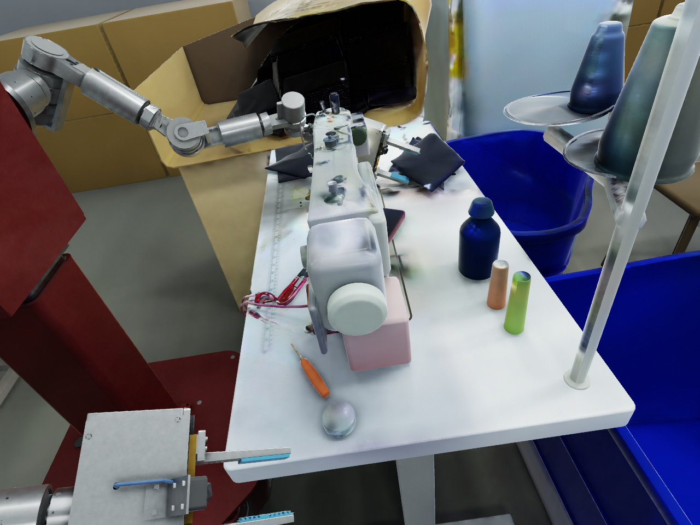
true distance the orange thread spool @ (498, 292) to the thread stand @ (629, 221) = 271mm.
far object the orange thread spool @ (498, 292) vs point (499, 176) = Point (499, 176).
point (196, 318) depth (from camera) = 1831mm.
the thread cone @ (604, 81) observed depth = 496mm.
